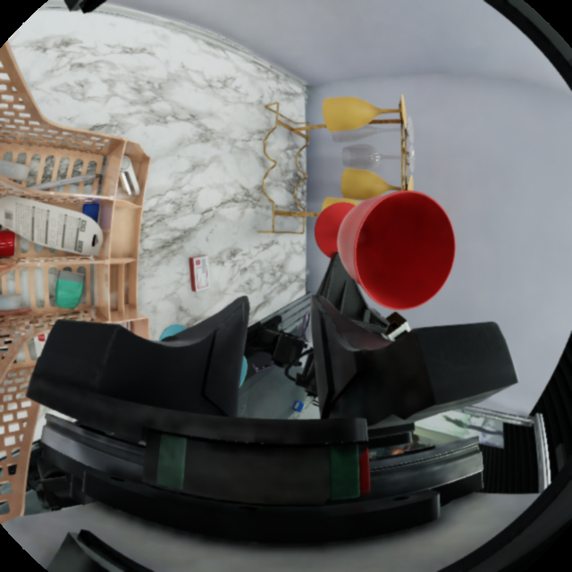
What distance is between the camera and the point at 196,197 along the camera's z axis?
0.460 meters

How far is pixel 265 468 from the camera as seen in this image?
25 mm

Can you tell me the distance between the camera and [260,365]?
73.9 centimetres

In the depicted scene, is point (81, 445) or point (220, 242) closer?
point (81, 445)

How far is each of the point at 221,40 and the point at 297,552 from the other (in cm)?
71.7

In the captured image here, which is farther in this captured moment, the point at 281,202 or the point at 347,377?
the point at 281,202

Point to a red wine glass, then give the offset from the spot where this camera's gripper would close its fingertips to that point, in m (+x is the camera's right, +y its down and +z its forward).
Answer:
[413,265], offset (0.117, -0.023, 0.067)

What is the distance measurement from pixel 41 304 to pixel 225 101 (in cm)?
52.5

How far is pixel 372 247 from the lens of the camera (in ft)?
0.837

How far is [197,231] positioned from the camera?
481 millimetres

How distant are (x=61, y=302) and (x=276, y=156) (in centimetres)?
59.8

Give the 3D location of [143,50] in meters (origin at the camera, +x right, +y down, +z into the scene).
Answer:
(-0.252, -0.417, 0.264)

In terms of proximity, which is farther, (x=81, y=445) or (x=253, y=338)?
(x=253, y=338)

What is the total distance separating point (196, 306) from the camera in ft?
1.684

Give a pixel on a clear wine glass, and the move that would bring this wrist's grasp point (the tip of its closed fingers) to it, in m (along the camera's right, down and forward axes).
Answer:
(362,158), offset (0.189, -0.315, 0.409)

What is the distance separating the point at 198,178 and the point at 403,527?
1.743ft

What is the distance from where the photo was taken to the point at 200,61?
1.193ft

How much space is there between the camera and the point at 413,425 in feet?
0.221

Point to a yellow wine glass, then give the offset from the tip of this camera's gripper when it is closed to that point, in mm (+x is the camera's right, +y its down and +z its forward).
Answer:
(358, 183), offset (176, -248, 417)

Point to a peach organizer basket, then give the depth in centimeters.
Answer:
(115,218), 32.0 centimeters

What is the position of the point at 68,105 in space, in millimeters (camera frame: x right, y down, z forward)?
(-321, -267, 210)
